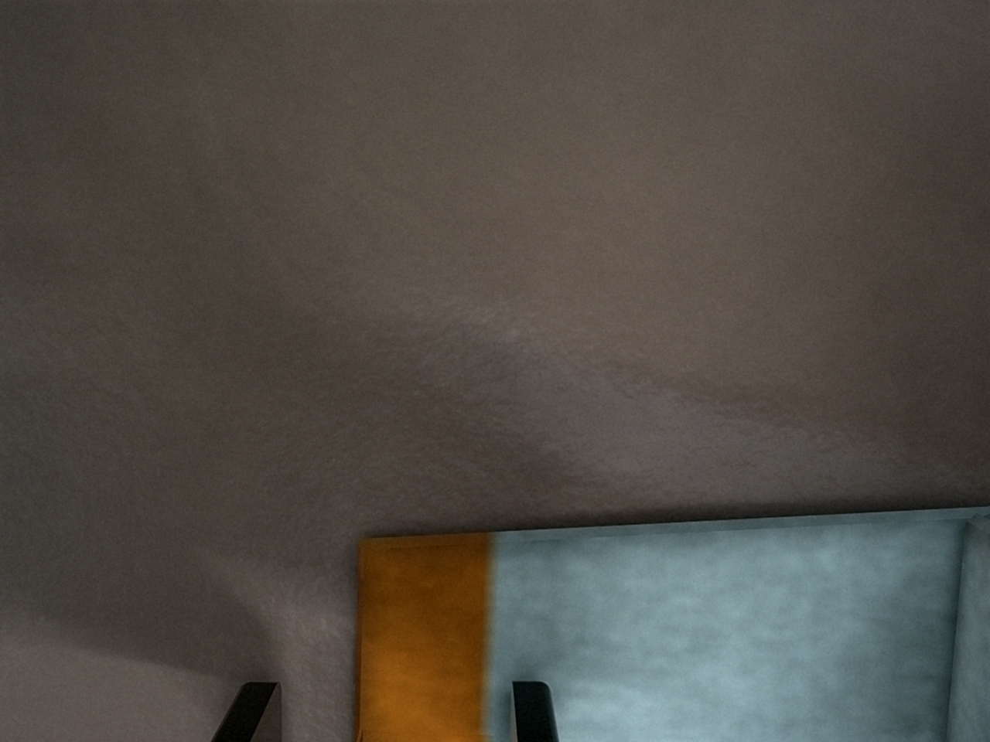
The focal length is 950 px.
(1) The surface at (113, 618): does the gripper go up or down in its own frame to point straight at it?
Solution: Up
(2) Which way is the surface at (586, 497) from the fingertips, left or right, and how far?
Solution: 3.2 centimetres right
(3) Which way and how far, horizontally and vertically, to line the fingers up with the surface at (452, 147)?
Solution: 1.0 centimetres right and 9.7 centimetres up
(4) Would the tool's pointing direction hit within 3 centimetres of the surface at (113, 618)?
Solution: Nope
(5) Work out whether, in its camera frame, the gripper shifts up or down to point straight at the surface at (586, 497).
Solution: Up
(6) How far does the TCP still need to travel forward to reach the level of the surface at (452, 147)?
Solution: 0.7 centimetres
